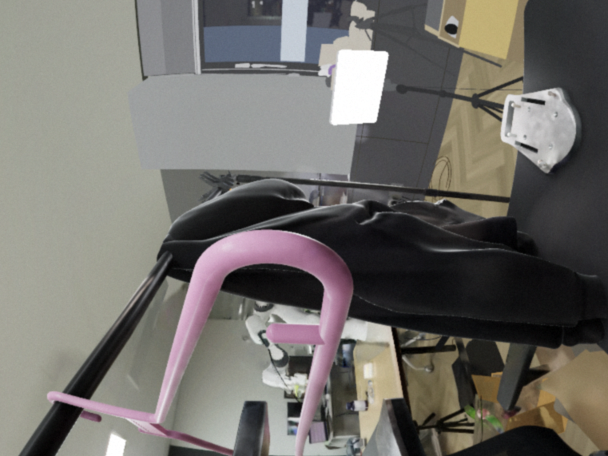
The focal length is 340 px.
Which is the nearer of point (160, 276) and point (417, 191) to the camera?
point (160, 276)

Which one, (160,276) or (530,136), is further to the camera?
(530,136)

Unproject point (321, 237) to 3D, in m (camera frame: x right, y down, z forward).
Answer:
(0.023, 0.013, 0.448)

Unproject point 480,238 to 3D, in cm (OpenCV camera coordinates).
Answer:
(31.6, 1.7, 55.1)

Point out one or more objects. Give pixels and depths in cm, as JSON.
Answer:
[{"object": "silver-grey metal plate", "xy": [544, 121], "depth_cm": 59.4}, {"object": "clothes rack", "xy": [53, 434], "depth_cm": 15.6}, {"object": "pink coat hanger", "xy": [203, 284], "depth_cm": 7.1}]

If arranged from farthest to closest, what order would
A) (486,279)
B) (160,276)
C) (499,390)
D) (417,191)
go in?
(417,191) → (499,390) → (486,279) → (160,276)

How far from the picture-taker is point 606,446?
0.45 m

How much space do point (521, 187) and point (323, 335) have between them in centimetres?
84.2

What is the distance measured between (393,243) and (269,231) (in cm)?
39.6

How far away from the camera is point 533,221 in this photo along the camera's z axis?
675 mm

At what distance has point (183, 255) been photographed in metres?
0.47

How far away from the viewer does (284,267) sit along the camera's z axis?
1.501 ft

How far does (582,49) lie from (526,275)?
19.33 inches

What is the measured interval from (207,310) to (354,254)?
37.4cm

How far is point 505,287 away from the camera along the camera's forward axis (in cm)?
42.9

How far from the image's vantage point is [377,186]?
3.988 ft

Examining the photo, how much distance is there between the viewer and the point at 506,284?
42.9 cm

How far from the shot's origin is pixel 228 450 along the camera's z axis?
25.7 cm
